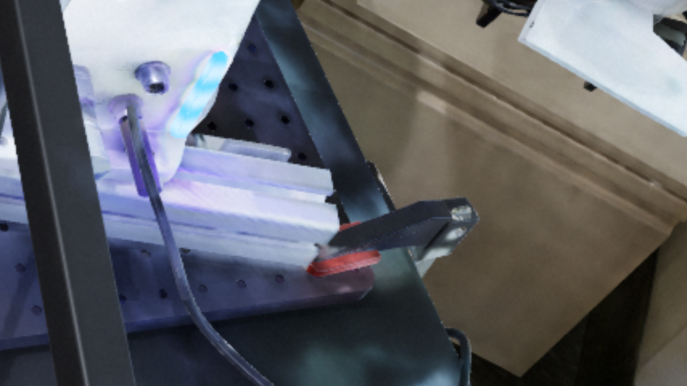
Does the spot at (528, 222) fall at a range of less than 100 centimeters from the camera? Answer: no
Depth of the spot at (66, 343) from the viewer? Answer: 84 centimeters
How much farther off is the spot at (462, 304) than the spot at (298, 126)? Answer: 85 centimeters
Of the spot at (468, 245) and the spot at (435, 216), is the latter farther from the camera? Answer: no
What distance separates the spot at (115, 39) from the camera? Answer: 126 centimeters
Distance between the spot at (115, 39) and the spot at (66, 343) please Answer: 43 centimeters
